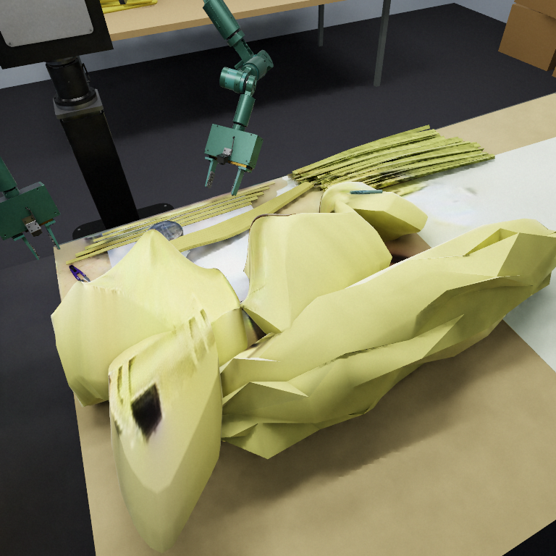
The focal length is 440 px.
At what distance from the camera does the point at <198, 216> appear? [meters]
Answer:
1.42 metres
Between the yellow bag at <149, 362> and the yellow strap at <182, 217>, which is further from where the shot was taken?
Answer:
The yellow strap
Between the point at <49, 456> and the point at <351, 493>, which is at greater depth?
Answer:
The point at <49, 456>
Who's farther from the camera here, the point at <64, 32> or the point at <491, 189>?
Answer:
The point at <491, 189>
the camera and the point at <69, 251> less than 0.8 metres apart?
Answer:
No
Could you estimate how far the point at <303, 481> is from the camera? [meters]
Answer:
0.86 metres
